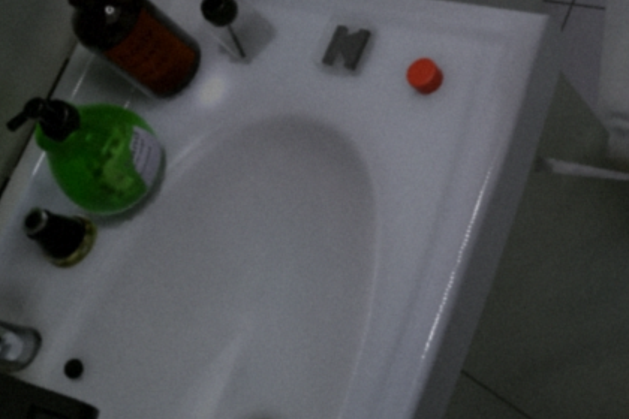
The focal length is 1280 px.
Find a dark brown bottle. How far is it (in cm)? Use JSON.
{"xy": [105, 27], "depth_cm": 120.1}
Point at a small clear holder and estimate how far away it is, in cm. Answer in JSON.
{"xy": [238, 39], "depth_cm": 123.2}
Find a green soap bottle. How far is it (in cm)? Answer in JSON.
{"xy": [98, 139], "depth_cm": 119.9}
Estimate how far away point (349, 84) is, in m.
1.178
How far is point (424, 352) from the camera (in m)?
1.010
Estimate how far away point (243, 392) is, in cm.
126.5
